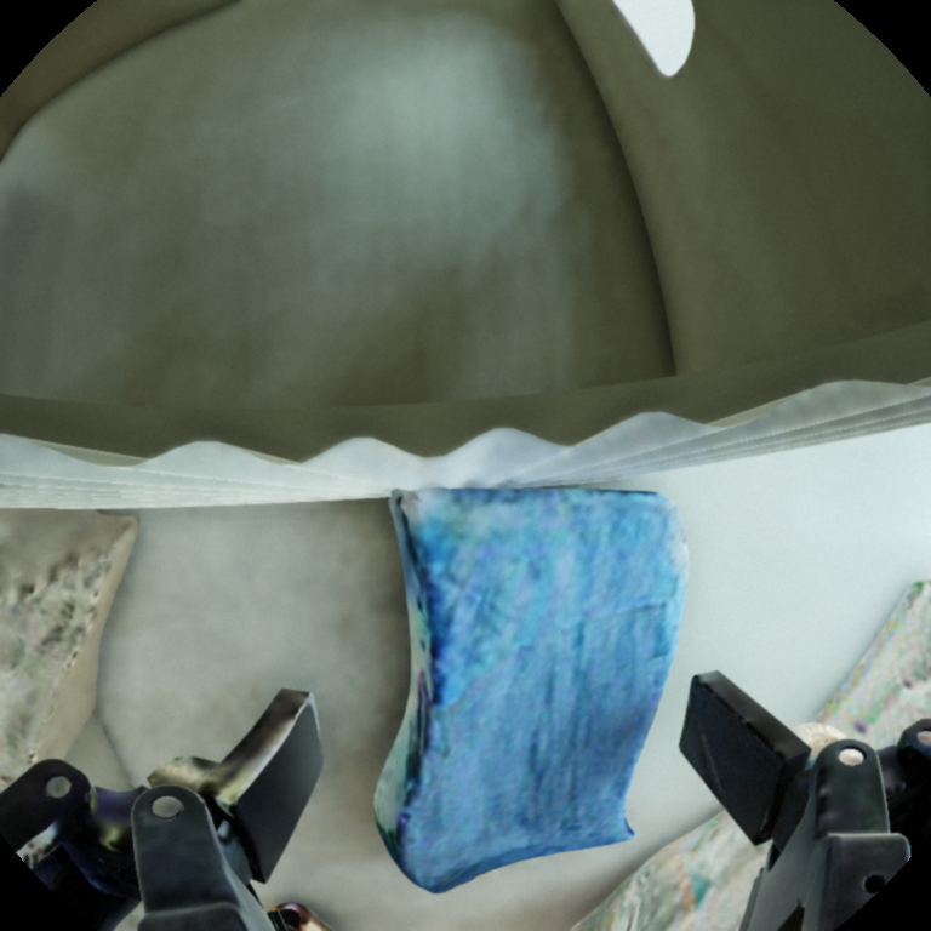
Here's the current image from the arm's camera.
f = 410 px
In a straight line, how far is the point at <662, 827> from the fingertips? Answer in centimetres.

around 9.5 cm

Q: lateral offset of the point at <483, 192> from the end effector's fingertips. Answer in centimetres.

left: 0.4 cm

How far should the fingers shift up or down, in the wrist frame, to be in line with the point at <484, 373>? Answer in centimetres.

up: 8.1 cm

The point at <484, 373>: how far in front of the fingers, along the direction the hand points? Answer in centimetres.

around 0.8 cm

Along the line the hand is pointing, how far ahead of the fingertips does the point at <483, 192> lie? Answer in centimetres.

around 0.9 cm

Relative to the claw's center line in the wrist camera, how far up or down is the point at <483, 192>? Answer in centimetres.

up: 13.5 cm

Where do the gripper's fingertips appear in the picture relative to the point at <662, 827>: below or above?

above

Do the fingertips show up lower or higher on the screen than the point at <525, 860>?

higher

